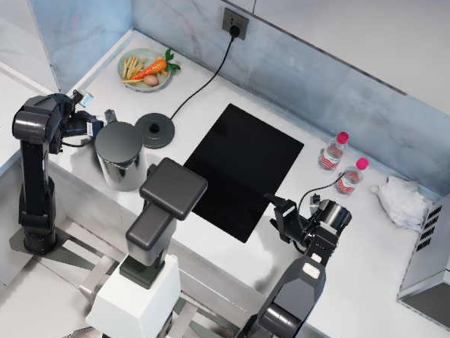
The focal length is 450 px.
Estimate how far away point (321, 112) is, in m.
1.537
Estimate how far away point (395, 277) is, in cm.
142.1
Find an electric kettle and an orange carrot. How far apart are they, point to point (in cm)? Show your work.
Electric kettle: at (129, 155), depth ~ 125.9 cm
Orange carrot: at (146, 72), depth ~ 163.9 cm
Offset across the image ~ 30.6 cm
Depth offset = 163.9 - 125.9 = 38.0 cm
Straight-line distance = sqrt(offset across the image**2 + depth offset**2) = sqrt(30.6**2 + 38.0**2) = 48.8 cm
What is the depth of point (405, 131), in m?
1.397
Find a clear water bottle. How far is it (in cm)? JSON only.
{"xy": [355, 174], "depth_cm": 139.1}
